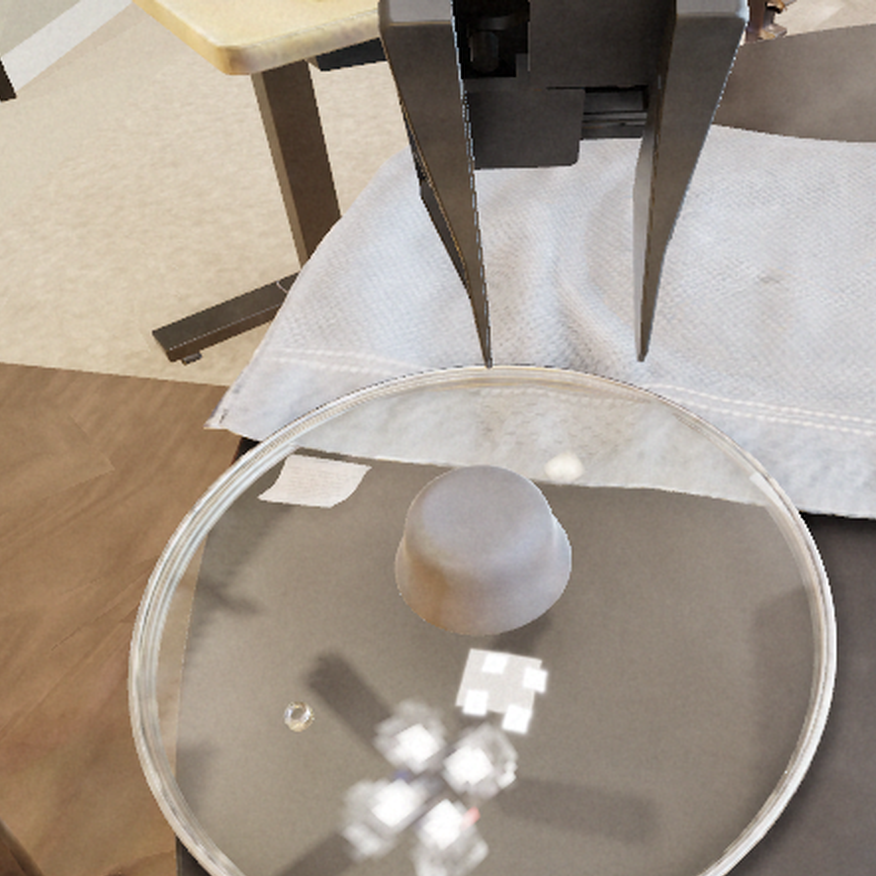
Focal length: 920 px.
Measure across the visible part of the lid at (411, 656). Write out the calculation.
Real size ≈ 26.0 cm
Opposite edges: (128, 656), (835, 656)
Apparent size = 835 − 128 = 707 px
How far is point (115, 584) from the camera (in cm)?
131.2
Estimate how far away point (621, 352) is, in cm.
45.6
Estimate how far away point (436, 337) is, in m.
0.48
